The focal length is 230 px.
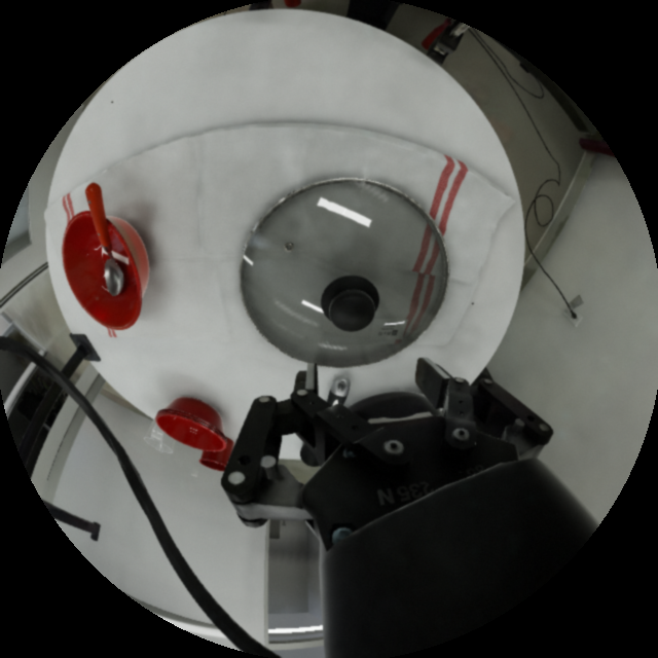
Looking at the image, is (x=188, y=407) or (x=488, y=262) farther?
(x=188, y=407)

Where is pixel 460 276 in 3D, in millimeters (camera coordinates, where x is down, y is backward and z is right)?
(-67, -253, 165)

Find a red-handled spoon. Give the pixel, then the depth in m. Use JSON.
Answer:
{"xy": [112, 284], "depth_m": 0.220}

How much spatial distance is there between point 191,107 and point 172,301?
9.72 inches

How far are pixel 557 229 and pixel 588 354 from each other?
0.729m

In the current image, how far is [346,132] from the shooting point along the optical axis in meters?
0.149

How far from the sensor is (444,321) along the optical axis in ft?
0.990

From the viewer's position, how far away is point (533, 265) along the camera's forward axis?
92.1 cm

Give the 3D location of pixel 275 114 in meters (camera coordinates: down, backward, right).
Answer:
(-0.201, -0.146, -0.051)

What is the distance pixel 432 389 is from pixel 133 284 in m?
0.366

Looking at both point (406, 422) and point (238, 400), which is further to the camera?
point (238, 400)

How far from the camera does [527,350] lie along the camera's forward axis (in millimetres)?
871

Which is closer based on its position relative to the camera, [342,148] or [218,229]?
[342,148]

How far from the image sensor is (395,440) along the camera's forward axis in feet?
0.214

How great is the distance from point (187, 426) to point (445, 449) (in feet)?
1.828

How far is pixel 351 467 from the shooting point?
0.218 ft

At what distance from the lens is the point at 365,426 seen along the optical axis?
0.258ft

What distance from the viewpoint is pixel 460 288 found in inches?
10.55

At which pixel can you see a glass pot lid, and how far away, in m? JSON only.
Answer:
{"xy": [351, 246], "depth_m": 0.205}
